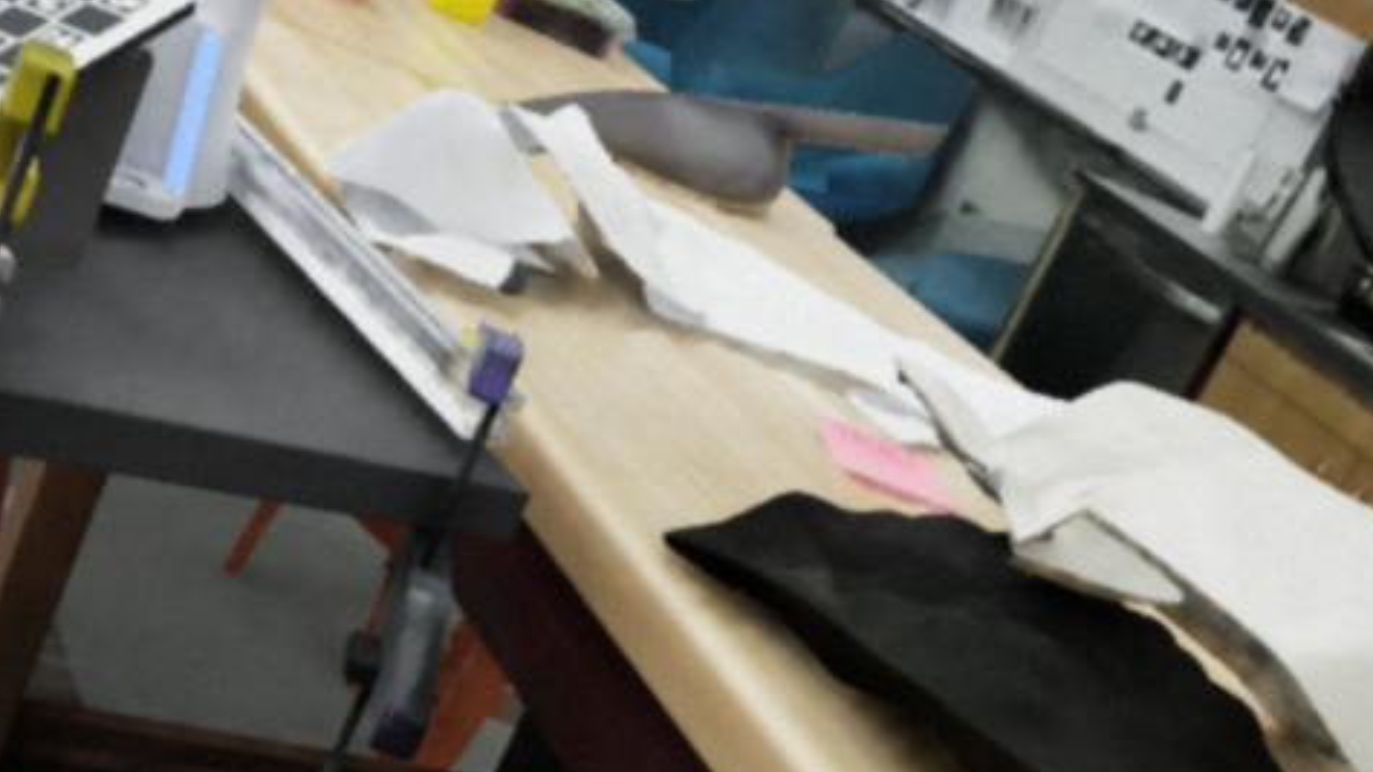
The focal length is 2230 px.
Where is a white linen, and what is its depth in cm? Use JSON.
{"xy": [443, 166], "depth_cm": 125.0}
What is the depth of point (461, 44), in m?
2.00
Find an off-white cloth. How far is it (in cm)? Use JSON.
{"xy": [1232, 565], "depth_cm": 86.9}
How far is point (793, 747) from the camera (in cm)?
86.0
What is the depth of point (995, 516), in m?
1.32
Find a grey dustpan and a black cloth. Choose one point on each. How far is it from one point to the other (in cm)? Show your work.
Grey dustpan: at (637, 134), depth ≈ 179.8 cm
Black cloth: at (946, 623), depth ≈ 84.7 cm
Offset across the image ≈ 42.1 cm
Depth offset = 179.8 − 84.7 = 95.1 cm
Total distance = √(offset across the image² + depth offset²) = √(42.1² + 95.1²) = 104.0 cm
